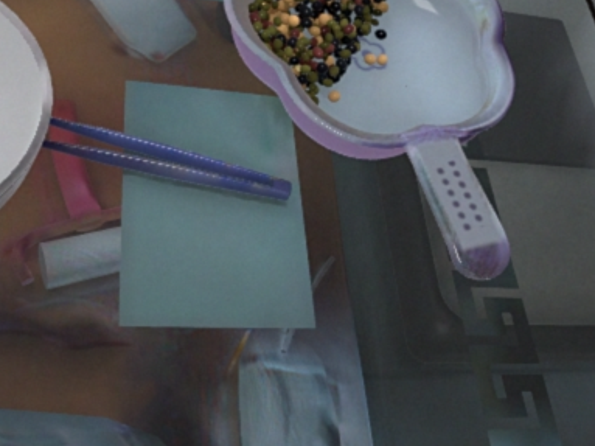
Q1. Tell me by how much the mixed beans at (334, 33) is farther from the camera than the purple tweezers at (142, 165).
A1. ~7.1 centimeters

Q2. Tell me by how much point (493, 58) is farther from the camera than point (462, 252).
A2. ~6.4 centimeters

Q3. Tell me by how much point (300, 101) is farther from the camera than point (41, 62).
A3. ~6.3 centimeters

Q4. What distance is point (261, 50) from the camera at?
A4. ~36.6 centimeters

